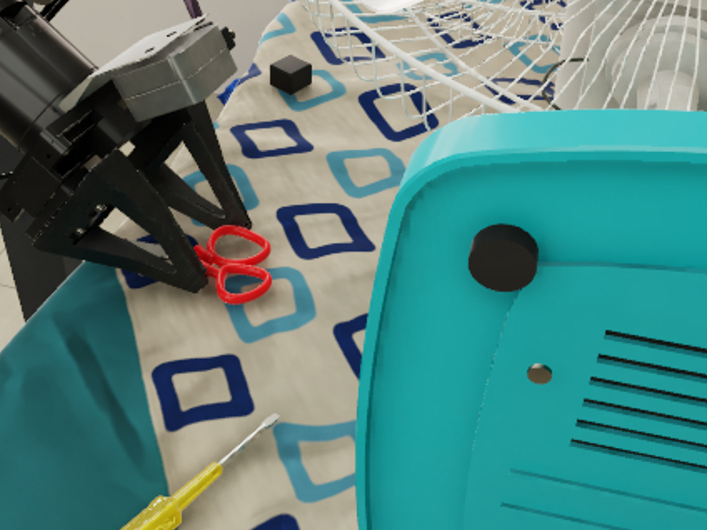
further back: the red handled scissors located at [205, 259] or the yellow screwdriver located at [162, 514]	the red handled scissors
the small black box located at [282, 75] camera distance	63 cm
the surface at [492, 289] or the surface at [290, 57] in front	the surface at [492, 289]
